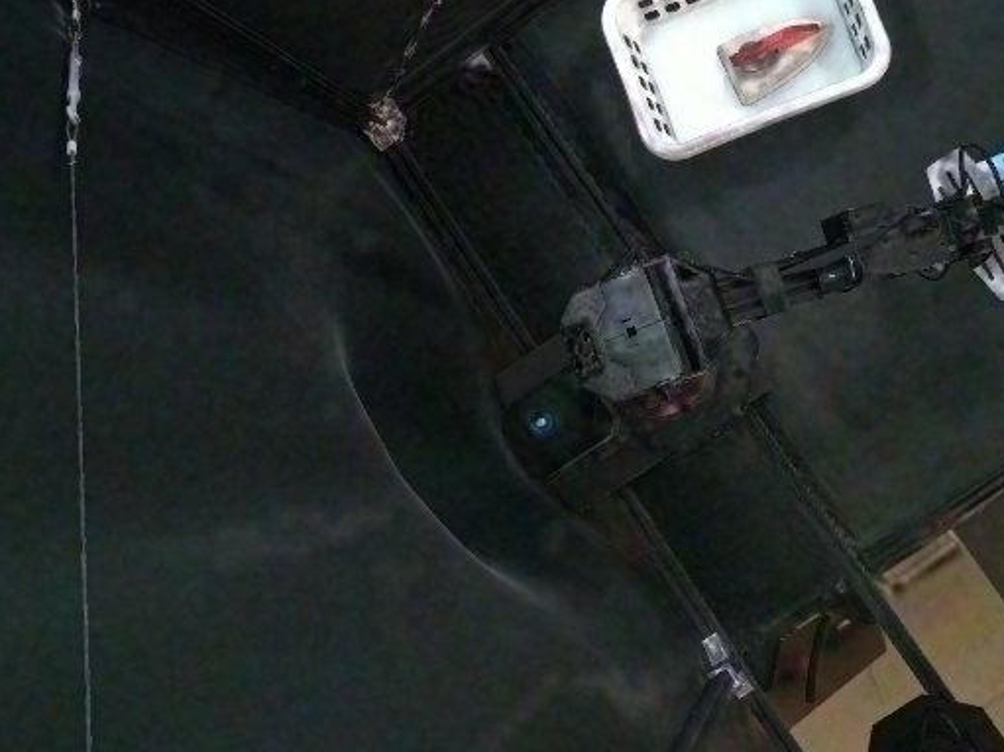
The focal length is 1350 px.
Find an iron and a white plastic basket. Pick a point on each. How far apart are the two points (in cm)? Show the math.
Iron: pixel (761, 57), depth ≈ 149.2 cm
White plastic basket: pixel (702, 126), depth ≈ 153.6 cm
Offset across the image ≈ 9.3 cm
Depth offset = 153.6 - 149.2 = 4.4 cm
Straight-line distance = sqrt(offset across the image^2 + depth offset^2) = sqrt(9.3^2 + 4.4^2) = 10.3 cm
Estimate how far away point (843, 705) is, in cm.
221.2
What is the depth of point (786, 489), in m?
1.481
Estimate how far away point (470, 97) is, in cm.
160.1
